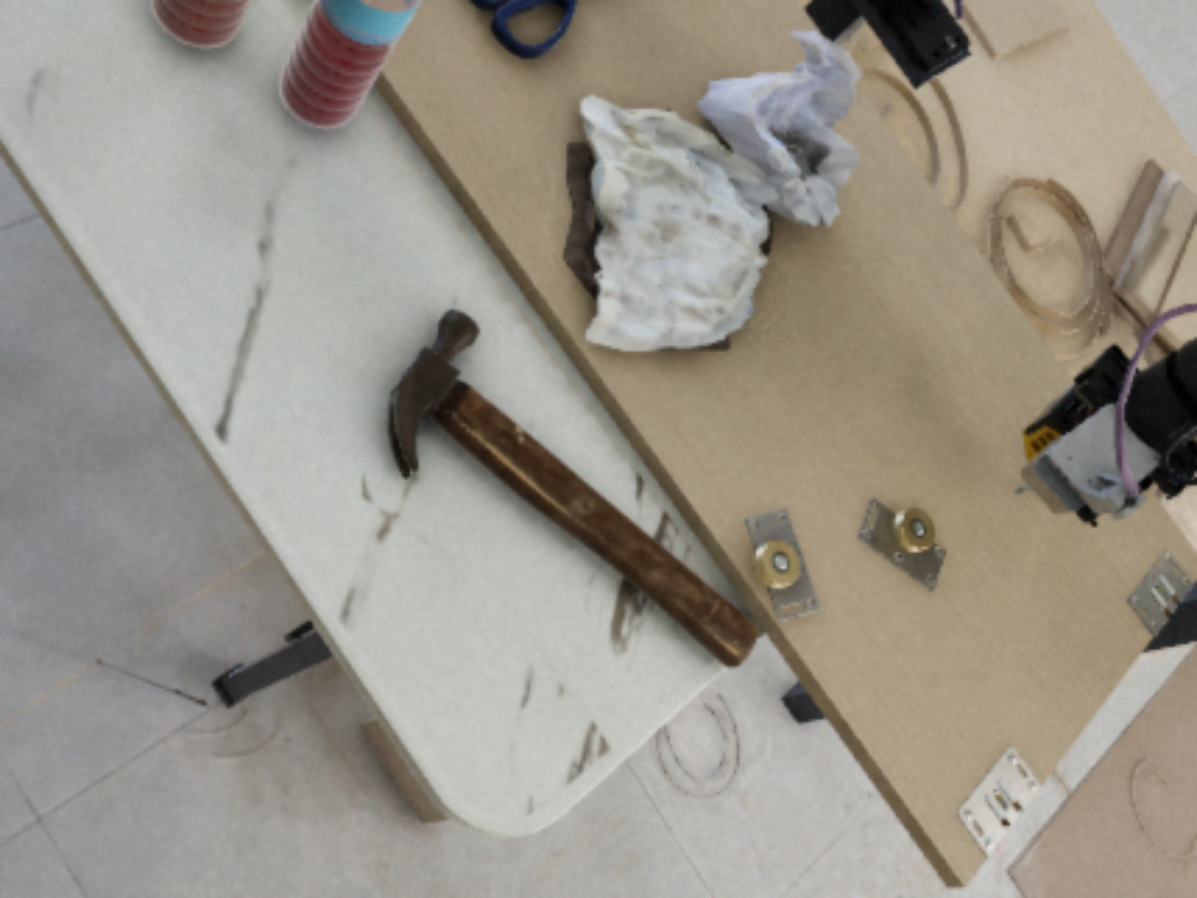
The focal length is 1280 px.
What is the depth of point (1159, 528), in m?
1.047
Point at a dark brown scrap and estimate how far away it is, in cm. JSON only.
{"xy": [584, 199], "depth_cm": 89.2}
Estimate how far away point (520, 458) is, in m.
0.795
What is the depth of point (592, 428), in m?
0.856
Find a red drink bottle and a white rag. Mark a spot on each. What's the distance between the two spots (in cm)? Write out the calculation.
Red drink bottle: at (311, 76), depth ≈ 78.7 cm
White rag: at (671, 274), depth ≈ 89.0 cm
Offset in the image plane ≈ 25.6 cm
Depth offset = 89.0 - 78.7 = 10.3 cm
Straight-line distance = sqrt(offset in the image plane^2 + depth offset^2) = sqrt(25.6^2 + 10.3^2) = 27.6 cm
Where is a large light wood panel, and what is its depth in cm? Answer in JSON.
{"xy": [1092, 124], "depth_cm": 242.2}
